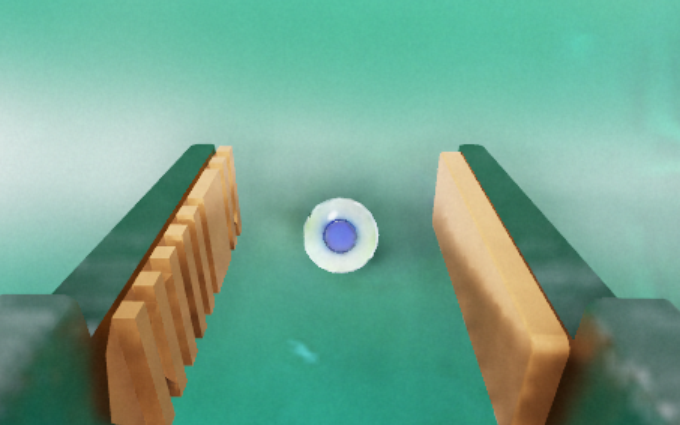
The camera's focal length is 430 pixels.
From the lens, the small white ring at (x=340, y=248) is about 3.3 in away.
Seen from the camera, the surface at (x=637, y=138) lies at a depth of 3.3 in.
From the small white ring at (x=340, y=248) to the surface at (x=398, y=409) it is 1.4 in.
